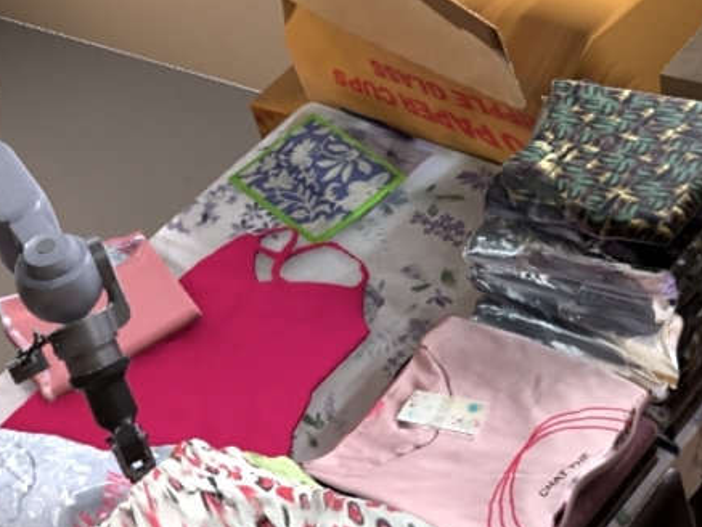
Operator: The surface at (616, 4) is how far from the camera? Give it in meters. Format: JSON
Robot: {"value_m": 2.15}
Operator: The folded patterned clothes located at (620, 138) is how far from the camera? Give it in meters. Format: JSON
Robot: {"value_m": 1.82}
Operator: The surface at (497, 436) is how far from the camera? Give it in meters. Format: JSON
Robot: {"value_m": 1.71}
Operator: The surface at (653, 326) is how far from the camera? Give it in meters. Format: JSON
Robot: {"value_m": 1.78}
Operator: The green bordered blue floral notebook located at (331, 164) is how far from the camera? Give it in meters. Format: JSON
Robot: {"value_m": 2.28}
